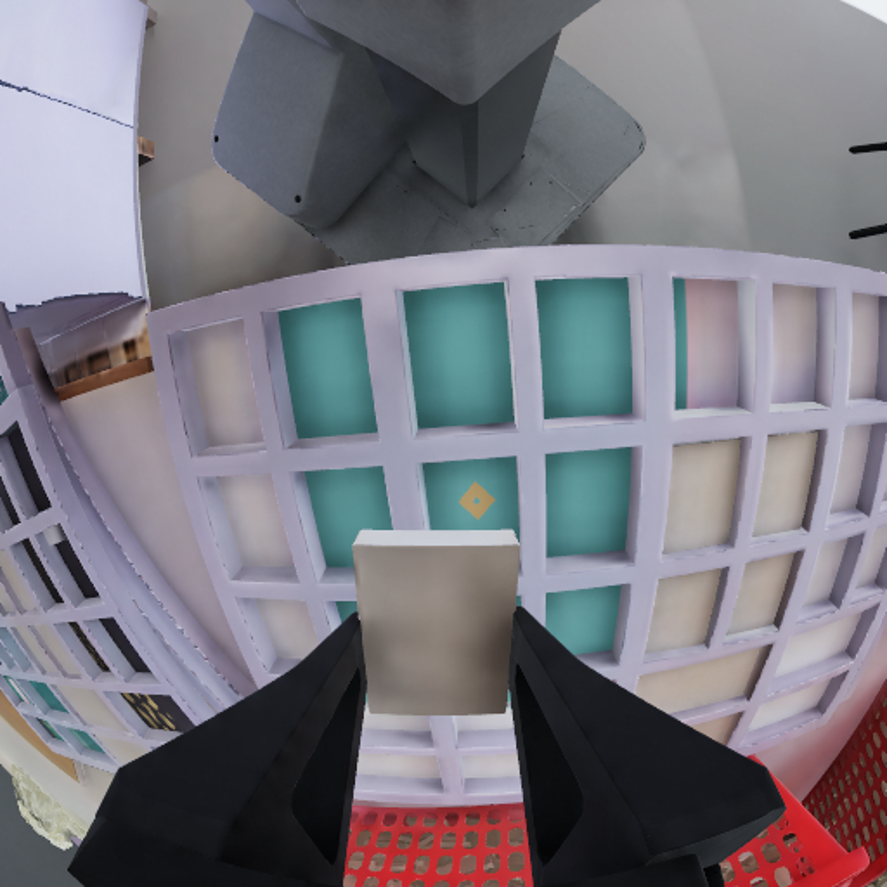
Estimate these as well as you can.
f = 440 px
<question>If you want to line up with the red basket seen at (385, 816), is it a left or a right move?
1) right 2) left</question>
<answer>2</answer>
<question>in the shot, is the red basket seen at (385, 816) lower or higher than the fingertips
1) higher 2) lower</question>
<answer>2</answer>
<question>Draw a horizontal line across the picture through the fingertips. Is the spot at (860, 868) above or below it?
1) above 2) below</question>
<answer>2</answer>
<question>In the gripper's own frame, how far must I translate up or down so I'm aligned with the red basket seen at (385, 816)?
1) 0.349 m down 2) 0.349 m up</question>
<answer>1</answer>
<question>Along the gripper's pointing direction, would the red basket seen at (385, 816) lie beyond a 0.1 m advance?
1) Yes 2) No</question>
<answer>2</answer>
